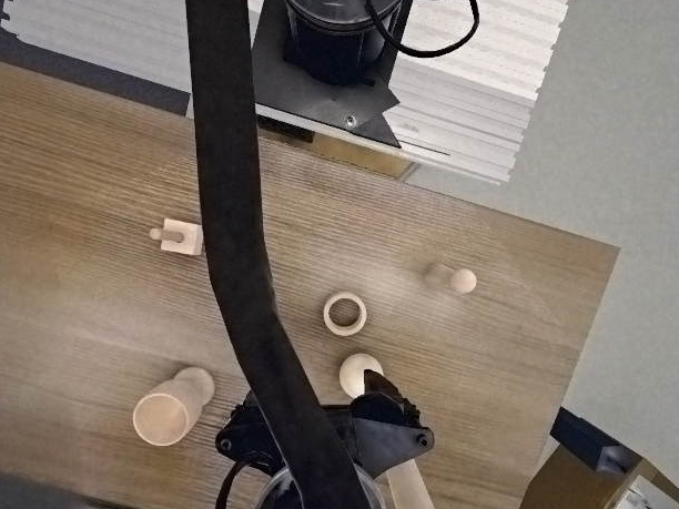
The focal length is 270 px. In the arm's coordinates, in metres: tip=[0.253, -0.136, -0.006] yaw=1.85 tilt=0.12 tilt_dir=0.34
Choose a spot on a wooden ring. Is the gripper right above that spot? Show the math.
Wooden ring: at (346, 332)
Where the gripper would land: (327, 345)
Offset right in the image ≈ 0.019 m
Offset up in the image ≈ 0.019 m
Image right, in the arm's axes = (cos(yaw), sin(yaw)) = (cos(1.85), sin(1.85)) = (-0.276, 0.961)
Image up, in the arm's axes = (-sin(yaw), cos(yaw)) = (-0.961, -0.276)
Move = offset right × image right + offset up × image up = 0.019 × (-0.276, 0.961) + 0.019 × (-0.961, -0.276) = (-0.024, 0.013) m
New position = tip + move = (0.253, -0.136) + (-0.024, 0.013) = (0.229, -0.123) m
Length of the move = √((-0.024)² + 0.013²) = 0.027 m
Lined up (within 0.02 m)? 0.027 ≥ 0.02, so no
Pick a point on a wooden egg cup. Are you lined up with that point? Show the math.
Wooden egg cup: at (175, 396)
Where the gripper would land: (327, 345)
Offset right in the image ≈ -0.123 m
Offset up in the image ≈ -0.023 m
Image right, in the arm's axes = (cos(yaw), sin(yaw)) = (cos(1.85), sin(1.85)) = (-0.276, 0.961)
Image up, in the arm's axes = (-sin(yaw), cos(yaw)) = (-0.961, -0.276)
Move = offset right × image right + offset up × image up = -0.123 × (-0.276, 0.961) + (-0.023) × (-0.961, -0.276) = (0.056, -0.112) m
New position = tip + move = (0.253, -0.136) + (0.056, -0.112) = (0.309, -0.248) m
Length of the move = √(0.056² + (-0.112)²) = 0.125 m
Lined up (within 0.02 m)? 0.125 ≥ 0.02, so no
